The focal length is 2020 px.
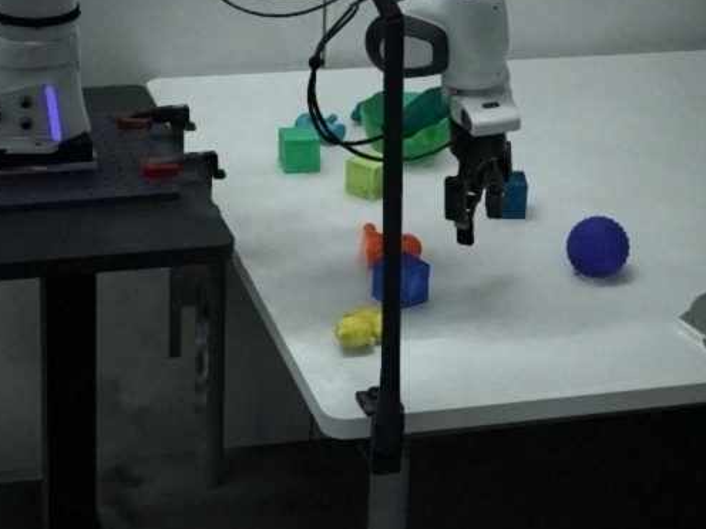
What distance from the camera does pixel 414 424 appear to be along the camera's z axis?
2.398 meters

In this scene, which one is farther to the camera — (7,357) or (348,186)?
(7,357)

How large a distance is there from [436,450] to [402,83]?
1724mm

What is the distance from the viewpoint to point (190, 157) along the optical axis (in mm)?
2690

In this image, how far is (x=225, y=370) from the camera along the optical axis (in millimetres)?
3701

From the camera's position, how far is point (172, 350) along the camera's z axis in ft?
9.906

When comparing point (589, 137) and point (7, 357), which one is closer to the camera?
point (589, 137)

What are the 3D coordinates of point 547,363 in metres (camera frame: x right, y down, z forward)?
(0.243, 0.124, 2.519)

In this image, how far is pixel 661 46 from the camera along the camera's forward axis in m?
3.659

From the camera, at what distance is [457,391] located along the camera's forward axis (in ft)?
8.011

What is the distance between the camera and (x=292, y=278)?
2719mm

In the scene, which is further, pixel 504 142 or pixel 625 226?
pixel 625 226

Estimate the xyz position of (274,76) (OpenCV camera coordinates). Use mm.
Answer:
(-135, -323, 3459)

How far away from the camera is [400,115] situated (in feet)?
7.148

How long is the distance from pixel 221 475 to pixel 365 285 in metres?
1.025

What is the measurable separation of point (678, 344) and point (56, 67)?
88.6 cm

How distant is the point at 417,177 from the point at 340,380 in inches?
26.68

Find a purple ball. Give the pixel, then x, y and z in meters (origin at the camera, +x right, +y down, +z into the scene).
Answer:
(591,255), at (0.321, -0.012, 2.721)

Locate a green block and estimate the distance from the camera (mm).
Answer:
(303,155), 3050 mm

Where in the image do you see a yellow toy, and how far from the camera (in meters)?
[352,326], 2.511 meters
